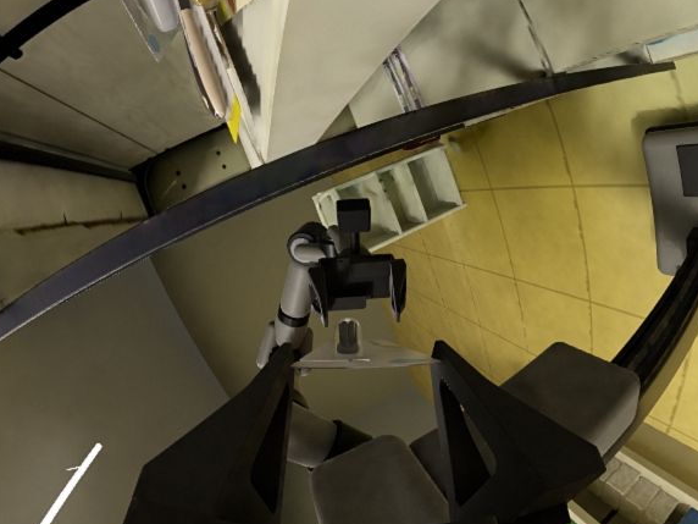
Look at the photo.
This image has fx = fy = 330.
The distance from the camera to pixel (x=344, y=440) is 40.9cm.
The distance from the camera to pixel (x=194, y=516) is 4.2cm.
The distance from the camera to pixel (x=532, y=97) is 35.4cm.
The distance from the camera to pixel (x=513, y=387) is 37.6cm.
The distance from the camera to pixel (x=607, y=10) is 22.5cm.
